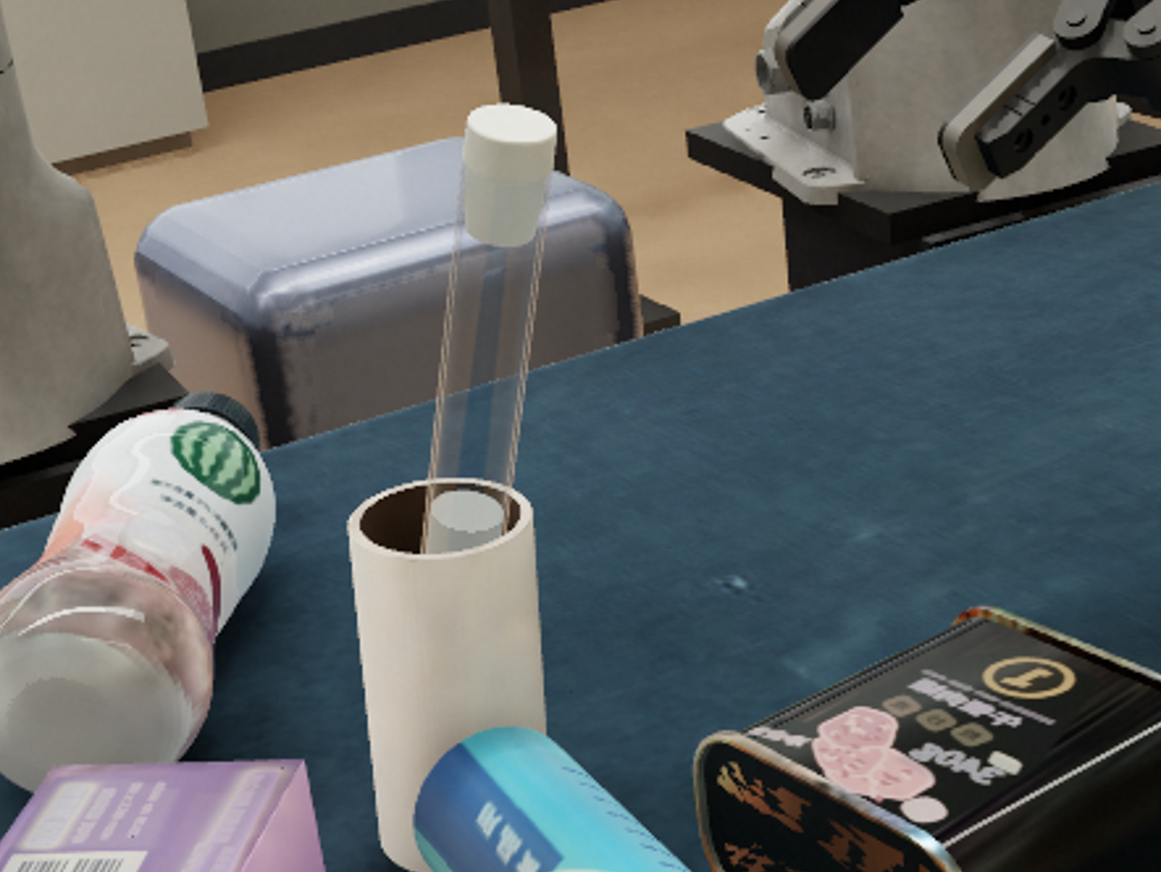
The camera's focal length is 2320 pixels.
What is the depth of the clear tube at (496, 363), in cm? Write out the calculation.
Real size ≈ 2.0 cm
Opposite edges: (441, 358), (527, 367)
Apparent size = √((527 − 441)² + (367 − 358)²) = 86 px
Distance from the camera = focal length × real size / apparent size = 2320 × 2.0 / 86 = 54.0 cm
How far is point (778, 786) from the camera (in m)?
0.55
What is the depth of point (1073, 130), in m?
1.08
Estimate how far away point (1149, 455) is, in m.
0.81
